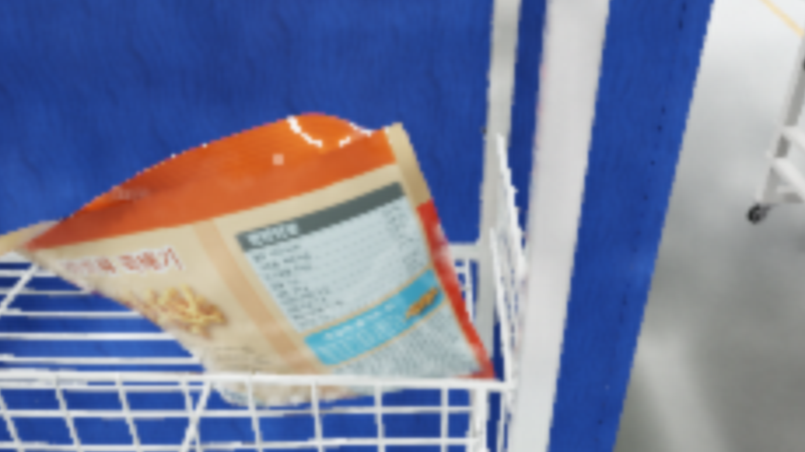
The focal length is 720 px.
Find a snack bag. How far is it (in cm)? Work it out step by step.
Position in the image: (236, 218)
Edges: (0, 237), (450, 250)
Size in pixels = √((450 - 0)² + (250 - 237)²) = 450 px
Real size ≈ 16.5 cm
Distance = focal length · real size / size in pixels = 720 · 16.5 / 450 = 26.4 cm
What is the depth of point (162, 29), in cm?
51.0
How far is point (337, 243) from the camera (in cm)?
26.0
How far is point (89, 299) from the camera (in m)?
0.647
